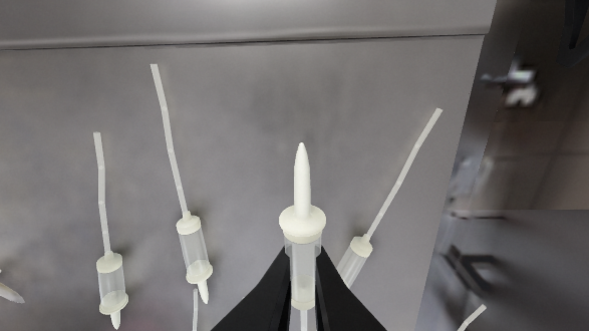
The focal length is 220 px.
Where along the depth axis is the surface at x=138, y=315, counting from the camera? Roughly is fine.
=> 21 centimetres.
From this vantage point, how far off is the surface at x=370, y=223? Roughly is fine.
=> 15 centimetres.
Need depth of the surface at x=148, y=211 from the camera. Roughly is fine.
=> 16 centimetres.
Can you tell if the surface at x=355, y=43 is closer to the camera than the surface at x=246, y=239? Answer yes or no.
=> Yes.
